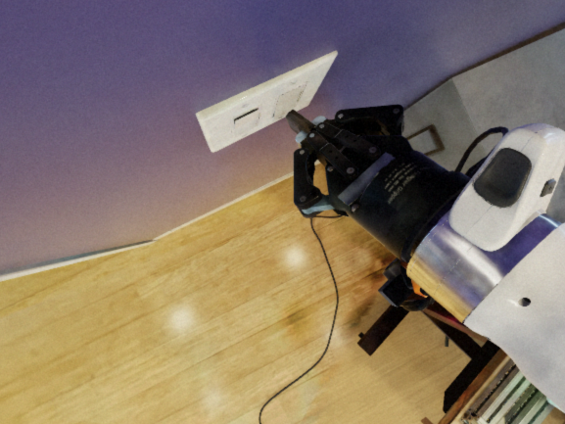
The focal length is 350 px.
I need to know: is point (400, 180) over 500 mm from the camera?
No.
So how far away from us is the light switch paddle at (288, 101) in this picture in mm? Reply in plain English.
From the viewpoint of this photo, the light switch paddle at (288, 101) is 343 mm away.
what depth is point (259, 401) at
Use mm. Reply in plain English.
Point (259, 401) sits 1481 mm from the camera.
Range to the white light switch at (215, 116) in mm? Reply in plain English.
Looking through the camera, the white light switch at (215, 116) is about 278 mm away.
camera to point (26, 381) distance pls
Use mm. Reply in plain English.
Relative to the camera, point (26, 381) sits at a depth of 1388 mm.
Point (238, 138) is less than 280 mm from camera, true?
No.
